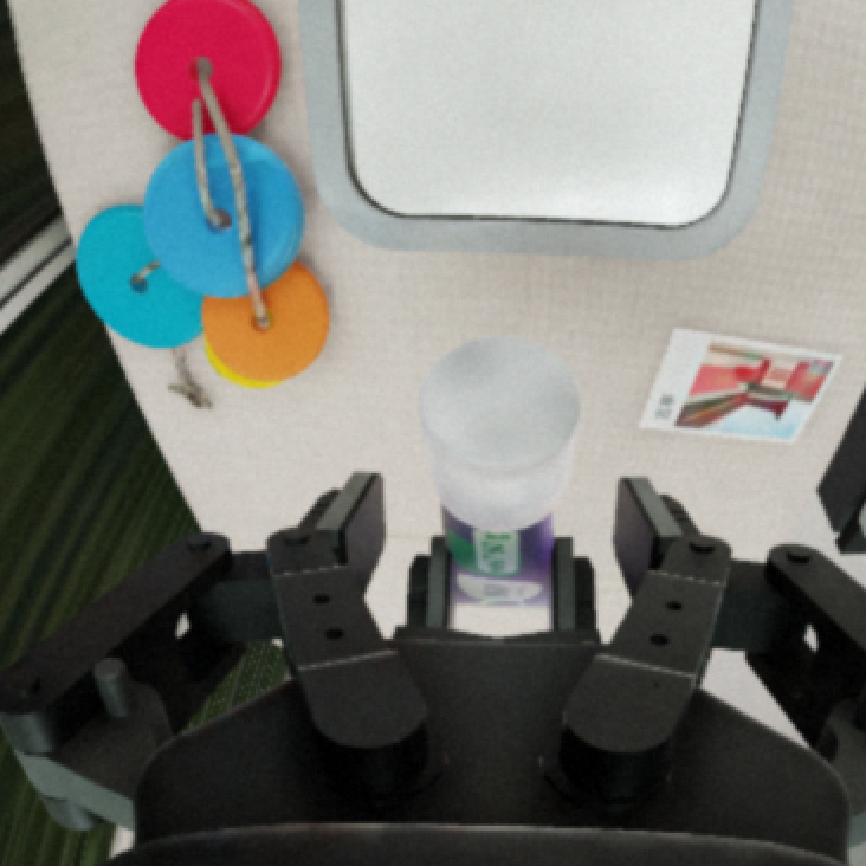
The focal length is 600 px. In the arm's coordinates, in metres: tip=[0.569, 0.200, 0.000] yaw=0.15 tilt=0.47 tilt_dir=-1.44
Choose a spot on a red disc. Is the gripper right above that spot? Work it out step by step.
Red disc: at (221, 15)
Spot straight below the gripper: (501, 458)
Gap right in the picture: about -0.157 m
Gap up in the picture: about 0.110 m
Picture right, in the arm's axes = (cos(yaw), sin(yaw)) = (cos(0.15), sin(0.15)) = (0.989, 0.149)
Picture up, in the arm's axes = (-sin(yaw), cos(yaw)) = (-0.149, 0.989)
Move = gap right * picture right + gap up * picture up = -0.157 * (0.989, 0.149) + 0.110 * (-0.149, 0.989) = (-0.172, 0.085) m
Target = tip + move = (0.569, 0.200) + (-0.172, 0.085) = (0.397, 0.285) m
Length of the move = sqrt((-0.172)^2 + 0.085^2) = 0.192 m
Lined up (within 0.02 m)? 0.192 >= 0.02, so no
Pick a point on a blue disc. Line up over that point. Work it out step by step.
Blue disc: at (169, 192)
Spot straight below the gripper: (501, 458)
Gap right in the picture: about -0.200 m
Gap up in the picture: about 0.012 m
Picture right, in the arm's axes = (cos(yaw), sin(yaw)) = (cos(0.15), sin(0.15)) = (0.989, 0.149)
Picture up, in the arm's axes = (-sin(yaw), cos(yaw)) = (-0.149, 0.989)
Move = gap right * picture right + gap up * picture up = -0.200 * (0.989, 0.149) + 0.012 * (-0.149, 0.989) = (-0.200, -0.018) m
Target = tip + move = (0.569, 0.200) + (-0.200, -0.018) = (0.369, 0.182) m
Length of the move = sqrt((-0.200)^2 + (-0.018)^2) = 0.201 m
Lined up already (within 0.02 m)? 0.201 >= 0.02, so no
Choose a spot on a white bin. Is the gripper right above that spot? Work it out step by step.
White bin: at (614, 67)
Spot straight below the gripper: (501, 458)
Gap right in the picture: about 0.030 m
Gap up in the picture: about 0.096 m
Picture right, in the arm's axes = (cos(yaw), sin(yaw)) = (cos(0.15), sin(0.15)) = (0.989, 0.149)
Picture up, in the arm's axes = (-sin(yaw), cos(yaw)) = (-0.149, 0.989)
Move = gap right * picture right + gap up * picture up = 0.030 * (0.989, 0.149) + 0.096 * (-0.149, 0.989) = (0.015, 0.099) m
Target = tip + move = (0.569, 0.200) + (0.015, 0.099) = (0.584, 0.299) m
Length of the move = sqrt(0.015^2 + 0.099^2) = 0.100 m
Lined up (within 0.02 m)? 0.100 >= 0.02, so no
